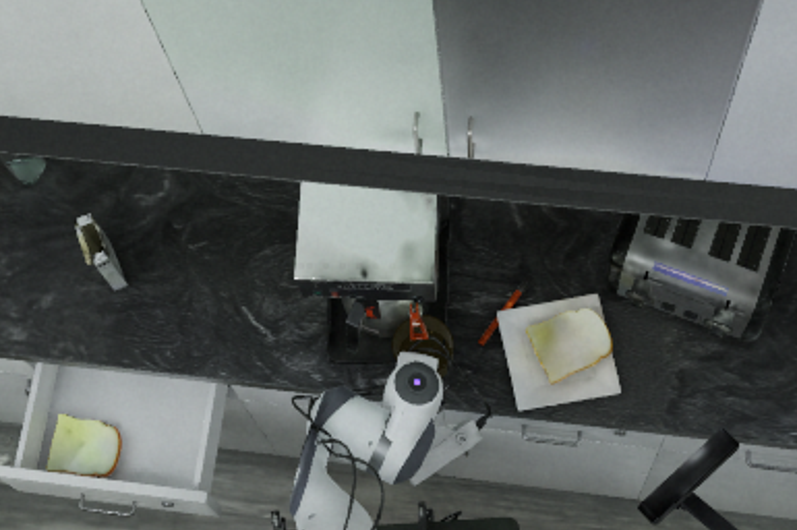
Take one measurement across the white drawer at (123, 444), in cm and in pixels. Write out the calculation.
Real span ≈ 36.7 cm
Edge pixels: (20, 432), (217, 455)
Apparent span = √((217 - 20)² + (455 - 432)²) = 198 px
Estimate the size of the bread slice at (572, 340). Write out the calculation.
Real span ≈ 13.2 cm
Edge pixels: (538, 356), (606, 325)
Apparent span = √((606 - 538)² + (356 - 325)²) = 75 px
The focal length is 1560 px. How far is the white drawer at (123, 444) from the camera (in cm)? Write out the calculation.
Depth = focal length · real span / apparent span = 1560 · 36.7 / 198 = 289.2 cm
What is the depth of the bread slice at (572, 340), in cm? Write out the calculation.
Depth = focal length · real span / apparent span = 1560 · 13.2 / 75 = 274.6 cm
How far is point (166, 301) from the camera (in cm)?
289.8
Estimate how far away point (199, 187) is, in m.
2.988
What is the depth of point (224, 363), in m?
2.837
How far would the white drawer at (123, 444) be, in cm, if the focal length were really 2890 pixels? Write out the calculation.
Depth = focal length · real span / apparent span = 2890 · 36.7 / 198 = 535.7 cm
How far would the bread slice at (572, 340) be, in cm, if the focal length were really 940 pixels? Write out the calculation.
Depth = focal length · real span / apparent span = 940 · 13.2 / 75 = 165.4 cm
